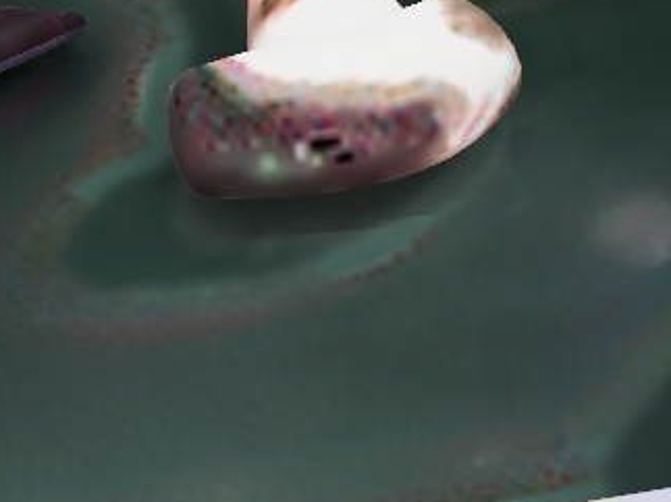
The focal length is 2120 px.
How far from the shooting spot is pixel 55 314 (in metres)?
0.495

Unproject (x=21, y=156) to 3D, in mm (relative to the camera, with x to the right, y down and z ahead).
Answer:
(-78, -23, 524)

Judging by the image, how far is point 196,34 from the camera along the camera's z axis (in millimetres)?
550

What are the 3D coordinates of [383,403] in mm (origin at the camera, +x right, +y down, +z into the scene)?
(11, 35, 481)

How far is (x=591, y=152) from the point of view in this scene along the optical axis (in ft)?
1.732

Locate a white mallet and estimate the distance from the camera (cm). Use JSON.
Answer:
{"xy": [314, 104], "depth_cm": 49.2}

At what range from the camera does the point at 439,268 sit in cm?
50.5

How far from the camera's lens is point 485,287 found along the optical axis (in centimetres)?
50.2

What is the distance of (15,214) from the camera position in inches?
20.17

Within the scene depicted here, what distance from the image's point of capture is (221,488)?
18.38 inches

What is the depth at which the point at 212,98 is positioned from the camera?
49.3cm
